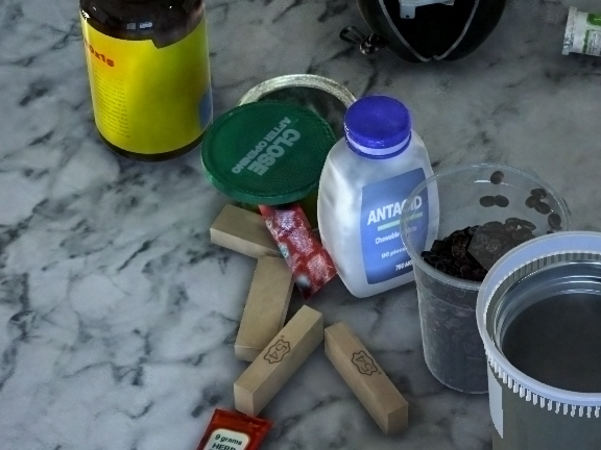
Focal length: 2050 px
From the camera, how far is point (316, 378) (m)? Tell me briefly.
Its depth is about 1.26 m.

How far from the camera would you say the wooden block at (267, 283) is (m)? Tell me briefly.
The wooden block at (267, 283) sits about 1.29 m away.

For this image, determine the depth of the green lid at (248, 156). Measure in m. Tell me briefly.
Somewhere near 1.29 m.

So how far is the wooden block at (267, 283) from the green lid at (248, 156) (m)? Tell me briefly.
About 0.08 m.

